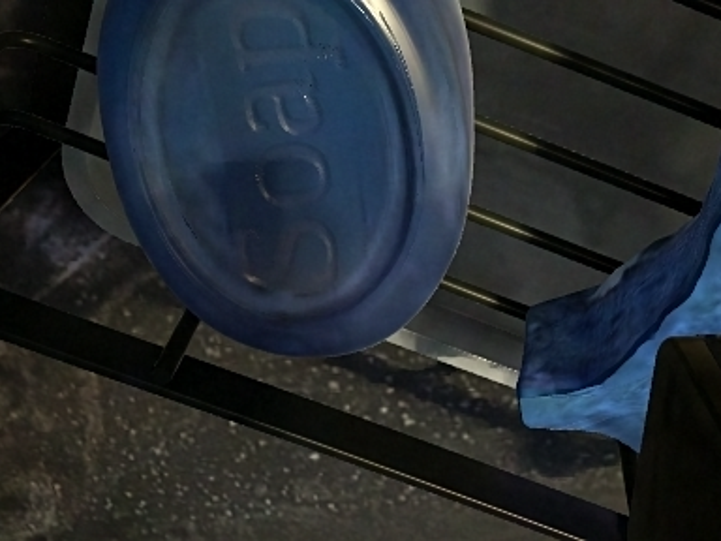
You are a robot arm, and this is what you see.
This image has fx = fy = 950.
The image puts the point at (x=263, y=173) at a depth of 5.5 inches.
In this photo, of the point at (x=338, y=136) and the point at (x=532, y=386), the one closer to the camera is the point at (x=338, y=136).
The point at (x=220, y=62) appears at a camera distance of 5.2 inches.
